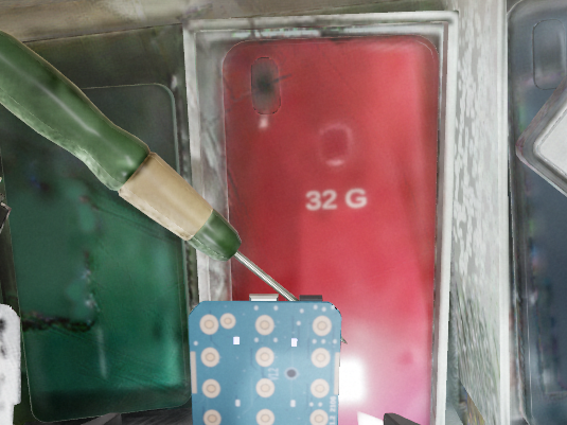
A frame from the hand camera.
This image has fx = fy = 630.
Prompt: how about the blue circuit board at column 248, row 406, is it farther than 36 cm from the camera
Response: No.

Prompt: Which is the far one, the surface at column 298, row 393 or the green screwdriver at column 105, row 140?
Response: The surface at column 298, row 393.

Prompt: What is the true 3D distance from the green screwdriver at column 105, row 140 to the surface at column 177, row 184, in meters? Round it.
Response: 0.02 m.

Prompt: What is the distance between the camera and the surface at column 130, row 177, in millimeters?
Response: 148 mm.

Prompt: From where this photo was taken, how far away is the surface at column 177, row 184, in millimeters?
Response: 152 mm.

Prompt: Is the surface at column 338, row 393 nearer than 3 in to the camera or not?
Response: No.

